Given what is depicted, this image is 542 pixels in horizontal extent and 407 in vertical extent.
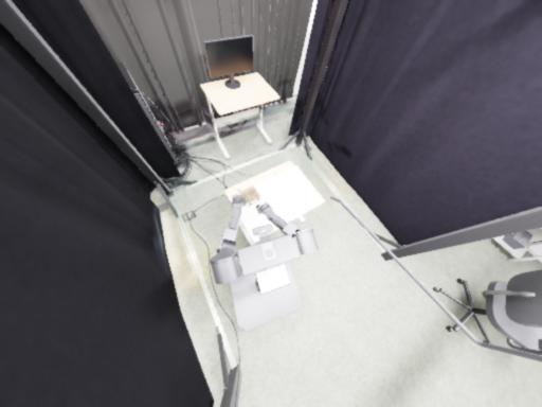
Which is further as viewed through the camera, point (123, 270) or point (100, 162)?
point (100, 162)

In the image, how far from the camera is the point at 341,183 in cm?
252.8

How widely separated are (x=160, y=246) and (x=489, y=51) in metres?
2.712

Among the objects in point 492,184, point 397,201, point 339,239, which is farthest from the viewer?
point 339,239

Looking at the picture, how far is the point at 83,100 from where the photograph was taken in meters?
1.069

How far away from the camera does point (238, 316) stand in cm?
146.7

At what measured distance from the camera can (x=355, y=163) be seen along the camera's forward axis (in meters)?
2.107

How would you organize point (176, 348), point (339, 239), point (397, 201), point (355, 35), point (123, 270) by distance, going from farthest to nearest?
point (339, 239), point (397, 201), point (355, 35), point (176, 348), point (123, 270)

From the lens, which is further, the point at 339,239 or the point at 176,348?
the point at 339,239

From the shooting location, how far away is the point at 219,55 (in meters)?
1.779

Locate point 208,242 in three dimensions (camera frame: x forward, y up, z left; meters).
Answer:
(1.963, -0.450, 0.733)

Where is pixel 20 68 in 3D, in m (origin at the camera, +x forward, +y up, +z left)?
(0.739, 0.592, 1.097)

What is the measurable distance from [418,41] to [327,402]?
113.72 inches

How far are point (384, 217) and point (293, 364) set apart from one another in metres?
1.846

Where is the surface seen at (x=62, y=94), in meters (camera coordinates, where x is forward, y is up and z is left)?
(1.055, 0.679, 1.302)

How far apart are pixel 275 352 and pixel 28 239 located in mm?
1835

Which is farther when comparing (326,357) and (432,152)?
(326,357)

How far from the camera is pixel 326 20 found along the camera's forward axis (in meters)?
1.538

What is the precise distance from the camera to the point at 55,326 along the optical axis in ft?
1.635

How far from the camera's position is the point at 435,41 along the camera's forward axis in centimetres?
110.2

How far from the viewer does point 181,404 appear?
905 millimetres

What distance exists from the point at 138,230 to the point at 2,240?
0.919 metres

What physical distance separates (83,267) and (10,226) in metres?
0.266
